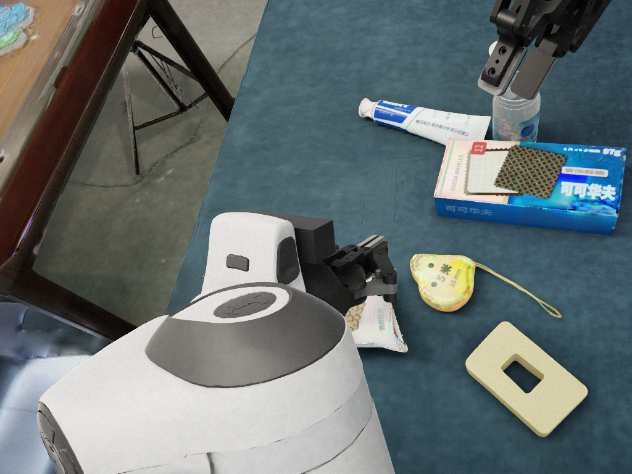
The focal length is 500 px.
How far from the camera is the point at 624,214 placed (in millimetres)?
623

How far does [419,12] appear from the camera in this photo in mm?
902

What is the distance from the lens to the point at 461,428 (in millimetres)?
567

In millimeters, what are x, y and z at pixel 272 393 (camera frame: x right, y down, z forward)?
(-18, 66, 213)

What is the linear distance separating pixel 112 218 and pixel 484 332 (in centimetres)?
170.4

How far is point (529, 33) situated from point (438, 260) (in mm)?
322

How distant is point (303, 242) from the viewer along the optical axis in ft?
1.151

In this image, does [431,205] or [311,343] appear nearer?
[311,343]

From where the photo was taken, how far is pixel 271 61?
0.965 metres

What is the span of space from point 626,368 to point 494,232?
21.5 cm

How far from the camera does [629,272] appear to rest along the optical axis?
23.23 inches

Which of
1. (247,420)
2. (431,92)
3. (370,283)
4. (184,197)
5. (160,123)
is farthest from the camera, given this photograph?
(160,123)

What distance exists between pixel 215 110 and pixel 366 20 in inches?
49.74

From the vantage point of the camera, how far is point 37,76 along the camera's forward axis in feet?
3.971

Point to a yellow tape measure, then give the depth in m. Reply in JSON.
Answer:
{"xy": [435, 271], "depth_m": 0.621}

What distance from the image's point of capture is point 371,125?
32.05 inches

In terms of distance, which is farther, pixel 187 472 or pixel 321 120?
pixel 321 120

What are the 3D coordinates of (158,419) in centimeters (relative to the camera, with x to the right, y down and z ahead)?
(-7.2, 8.4, 23.0)
